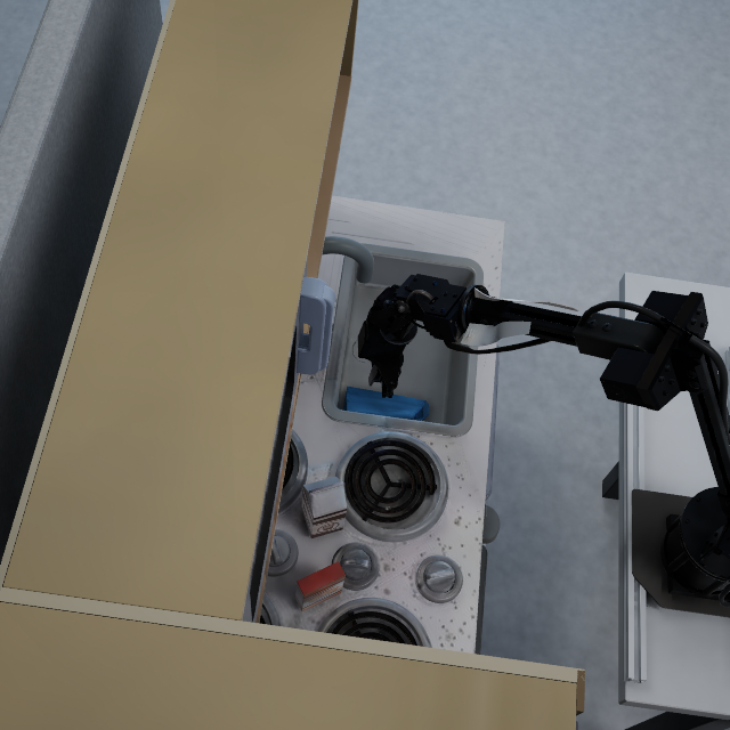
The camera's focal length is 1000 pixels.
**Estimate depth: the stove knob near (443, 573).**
1.110 m

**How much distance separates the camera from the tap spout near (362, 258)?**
1.107 m

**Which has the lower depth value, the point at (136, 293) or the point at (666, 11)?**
the point at (136, 293)

